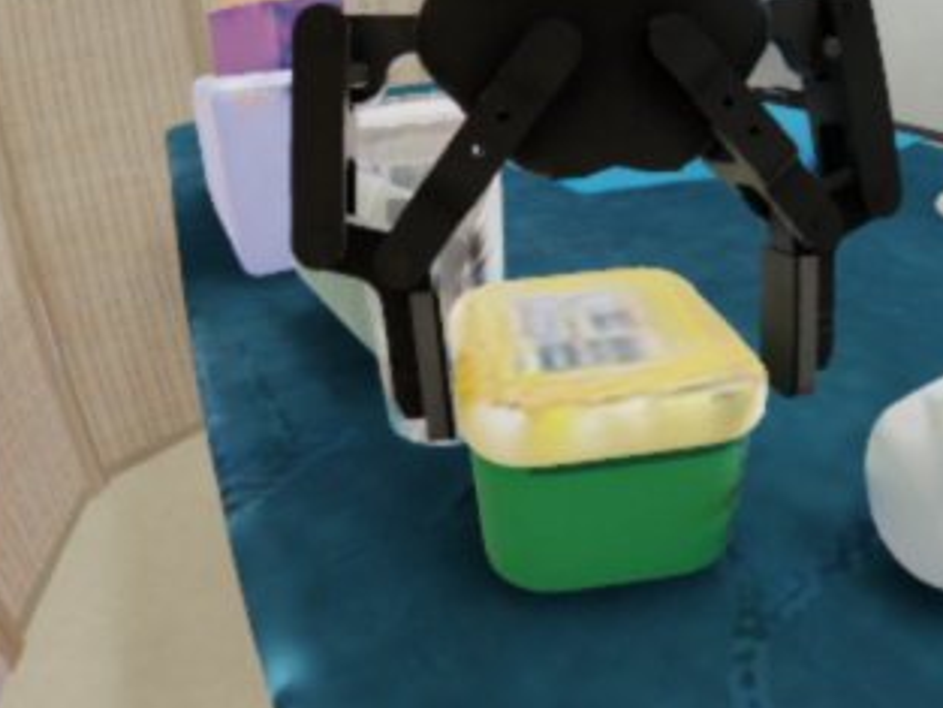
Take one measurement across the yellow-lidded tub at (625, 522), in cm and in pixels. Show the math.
Actual span ≈ 6.4 cm
Opposite edges: (482, 522), (737, 505)
Span in pixels = √((737 - 482)² + (522 - 505)²) = 256 px
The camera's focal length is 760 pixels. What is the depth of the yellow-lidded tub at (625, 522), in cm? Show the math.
Distance = focal length × actual span / span in pixels = 760 × 6.4 / 256 = 19.0 cm
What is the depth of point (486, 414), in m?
0.162
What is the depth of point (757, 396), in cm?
16.2
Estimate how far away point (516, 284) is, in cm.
22.7
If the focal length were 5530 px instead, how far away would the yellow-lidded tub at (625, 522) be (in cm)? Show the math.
Distance = focal length × actual span / span in pixels = 5530 × 6.4 / 256 = 138.2 cm
